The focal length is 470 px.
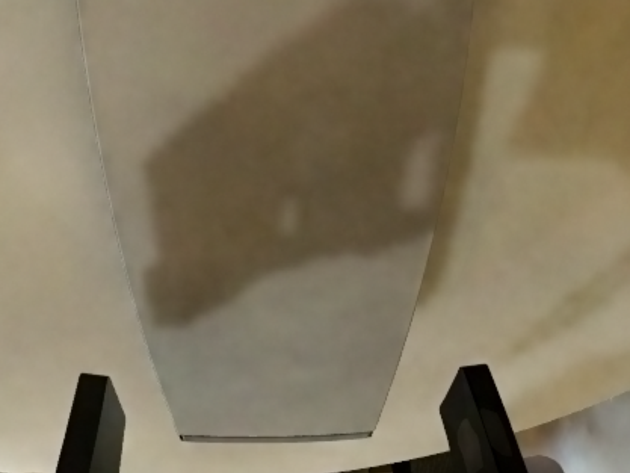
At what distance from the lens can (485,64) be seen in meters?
0.143

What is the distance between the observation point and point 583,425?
0.963 m

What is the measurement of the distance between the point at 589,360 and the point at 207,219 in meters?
0.279

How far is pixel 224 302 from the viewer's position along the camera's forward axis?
0.397 feet

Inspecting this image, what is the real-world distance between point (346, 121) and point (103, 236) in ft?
0.382

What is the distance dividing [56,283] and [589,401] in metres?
0.365

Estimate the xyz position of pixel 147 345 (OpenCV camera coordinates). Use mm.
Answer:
(-48, 33, 130)

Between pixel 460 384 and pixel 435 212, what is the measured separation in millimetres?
45

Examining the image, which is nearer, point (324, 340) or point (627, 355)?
point (324, 340)

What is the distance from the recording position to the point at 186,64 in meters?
0.082

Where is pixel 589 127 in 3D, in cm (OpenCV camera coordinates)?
(11.0, -3.9, 16.3)

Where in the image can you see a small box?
(260, 133)

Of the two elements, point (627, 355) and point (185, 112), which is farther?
point (627, 355)

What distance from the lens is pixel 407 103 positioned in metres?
0.092

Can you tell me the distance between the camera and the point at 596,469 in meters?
0.896

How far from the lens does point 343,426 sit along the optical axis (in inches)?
6.66

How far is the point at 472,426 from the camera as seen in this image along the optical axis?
10.7 cm
